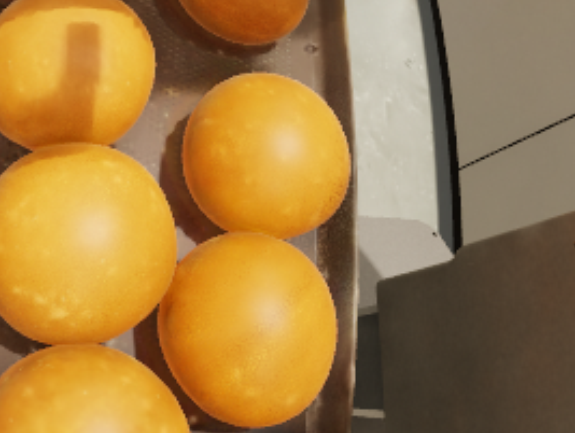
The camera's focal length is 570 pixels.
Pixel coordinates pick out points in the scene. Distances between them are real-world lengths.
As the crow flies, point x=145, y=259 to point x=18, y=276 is 2.3 inches.
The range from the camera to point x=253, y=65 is 14.8 inches.
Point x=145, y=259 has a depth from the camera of 9.8 inches.
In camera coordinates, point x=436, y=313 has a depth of 19.4 inches.
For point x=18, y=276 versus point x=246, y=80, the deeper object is point x=246, y=80.
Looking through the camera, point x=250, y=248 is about 11.0 inches away.
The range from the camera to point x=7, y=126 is 10.2 inches.
